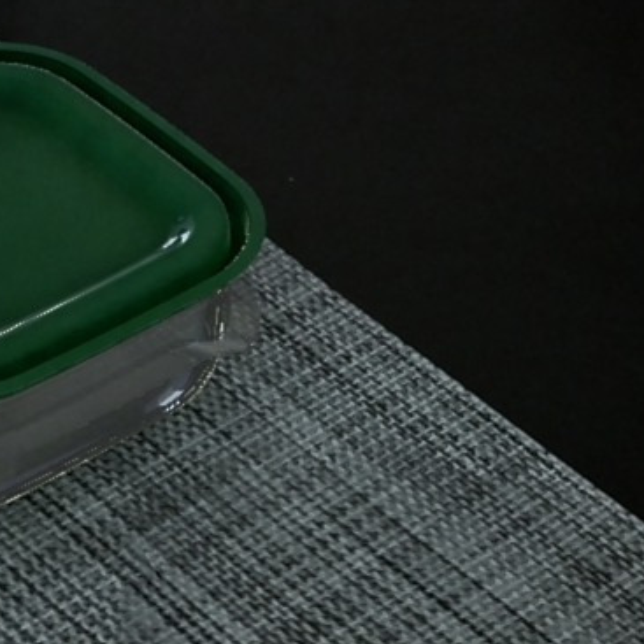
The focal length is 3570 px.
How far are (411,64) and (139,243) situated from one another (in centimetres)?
13.4

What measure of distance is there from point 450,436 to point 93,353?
0.266 feet

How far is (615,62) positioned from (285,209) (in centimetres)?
9.2

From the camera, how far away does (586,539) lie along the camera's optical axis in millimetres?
662

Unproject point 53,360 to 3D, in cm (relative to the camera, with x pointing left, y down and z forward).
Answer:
(4.7, 0.7, 62.9)

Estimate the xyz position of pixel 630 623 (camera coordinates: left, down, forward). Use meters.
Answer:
(-0.056, 0.054, 0.646)

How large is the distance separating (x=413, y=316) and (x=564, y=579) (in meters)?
0.079

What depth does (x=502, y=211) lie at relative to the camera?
738mm

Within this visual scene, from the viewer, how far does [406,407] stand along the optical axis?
2.256ft

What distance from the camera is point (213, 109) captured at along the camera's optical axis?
2.492 feet

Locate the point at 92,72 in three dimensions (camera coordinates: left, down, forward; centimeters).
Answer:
(4.5, -4.9, 69.6)

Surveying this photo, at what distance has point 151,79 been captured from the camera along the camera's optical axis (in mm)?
767

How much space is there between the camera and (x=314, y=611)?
2.110 ft

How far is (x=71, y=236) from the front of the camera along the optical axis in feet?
2.169

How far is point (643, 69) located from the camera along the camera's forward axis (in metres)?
0.779

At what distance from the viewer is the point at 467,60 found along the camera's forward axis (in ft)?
2.553
